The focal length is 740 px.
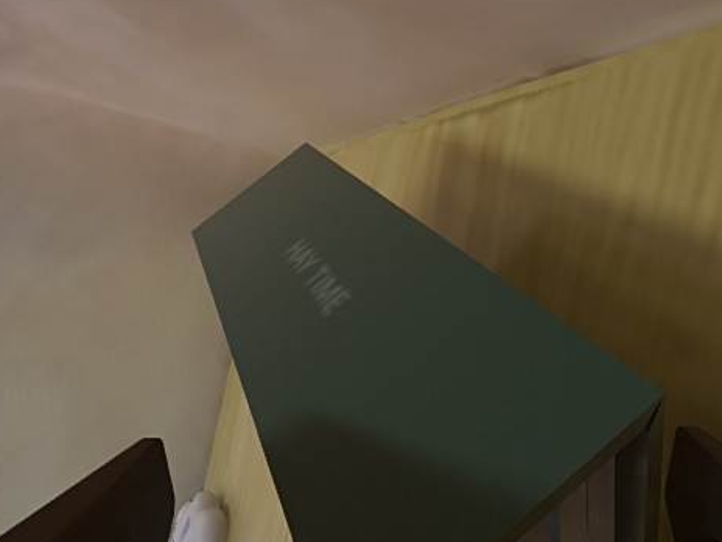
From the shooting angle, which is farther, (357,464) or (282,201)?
(282,201)

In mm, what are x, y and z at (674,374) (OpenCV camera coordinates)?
(59, 20, 139)

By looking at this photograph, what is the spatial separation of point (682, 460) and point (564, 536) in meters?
0.028

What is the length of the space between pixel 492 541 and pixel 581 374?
23 millimetres

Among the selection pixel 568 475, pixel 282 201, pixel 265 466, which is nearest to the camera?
pixel 568 475

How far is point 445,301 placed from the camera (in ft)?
0.391

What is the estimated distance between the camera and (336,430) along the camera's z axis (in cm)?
11.1

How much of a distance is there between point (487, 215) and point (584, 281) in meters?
0.051

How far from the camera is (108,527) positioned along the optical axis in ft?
0.310

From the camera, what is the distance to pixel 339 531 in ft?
0.310

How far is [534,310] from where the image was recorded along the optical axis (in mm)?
104

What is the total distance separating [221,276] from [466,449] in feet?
0.359

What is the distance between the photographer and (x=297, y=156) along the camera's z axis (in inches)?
9.01

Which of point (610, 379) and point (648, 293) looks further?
point (648, 293)

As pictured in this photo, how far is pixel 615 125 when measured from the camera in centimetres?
16.8

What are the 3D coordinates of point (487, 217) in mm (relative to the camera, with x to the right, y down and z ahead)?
(37, -16, 214)

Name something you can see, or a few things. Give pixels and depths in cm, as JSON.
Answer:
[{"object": "hay time book", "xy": [503, 482], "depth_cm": 8.4}]

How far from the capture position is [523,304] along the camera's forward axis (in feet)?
0.349
